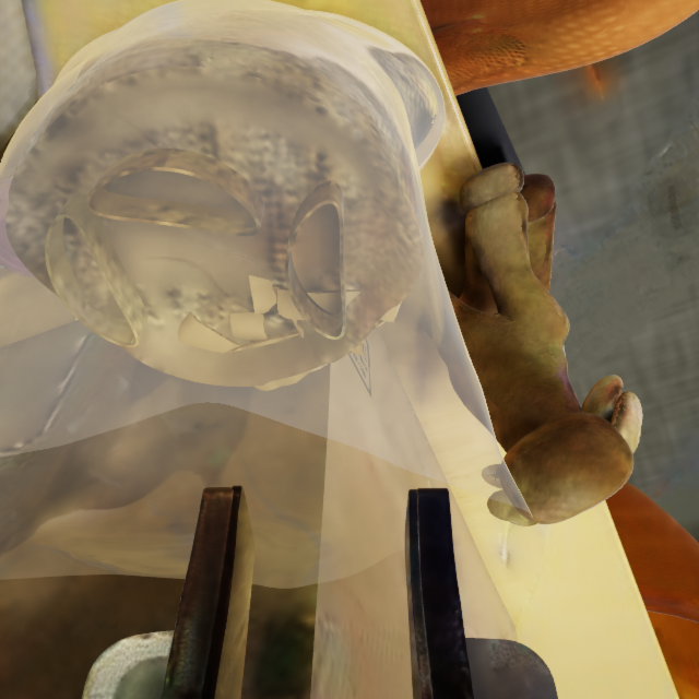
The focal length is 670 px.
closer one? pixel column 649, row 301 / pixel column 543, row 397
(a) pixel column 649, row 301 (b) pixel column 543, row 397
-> b
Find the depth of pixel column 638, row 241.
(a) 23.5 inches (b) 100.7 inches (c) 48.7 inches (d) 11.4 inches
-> c
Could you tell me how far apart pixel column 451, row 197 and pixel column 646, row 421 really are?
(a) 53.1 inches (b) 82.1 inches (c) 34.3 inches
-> a
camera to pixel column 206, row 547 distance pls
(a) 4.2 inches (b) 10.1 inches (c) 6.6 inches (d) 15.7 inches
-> a
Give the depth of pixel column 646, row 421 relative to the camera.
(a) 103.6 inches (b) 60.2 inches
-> b
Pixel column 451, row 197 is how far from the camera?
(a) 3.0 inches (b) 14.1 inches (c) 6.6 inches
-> b
